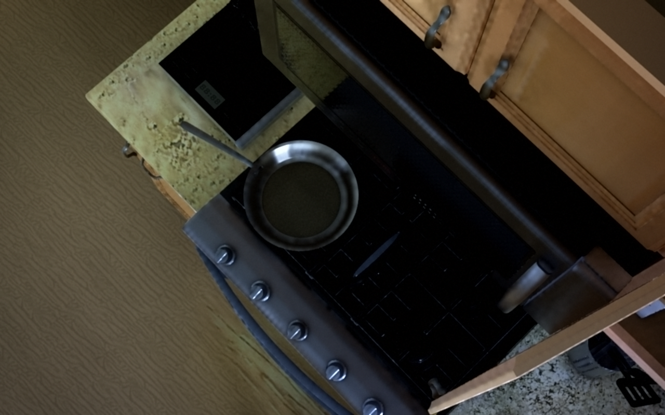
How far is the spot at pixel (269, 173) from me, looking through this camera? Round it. The camera sees the spot at pixel (269, 173) at a depth of 2.3 m.
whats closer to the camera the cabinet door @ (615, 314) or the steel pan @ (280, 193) In the comparison between the cabinet door @ (615, 314) and the steel pan @ (280, 193), the closer to the camera is the cabinet door.
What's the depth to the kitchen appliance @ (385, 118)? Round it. The camera is separated from the kitchen appliance @ (385, 118) by 1.5 m.
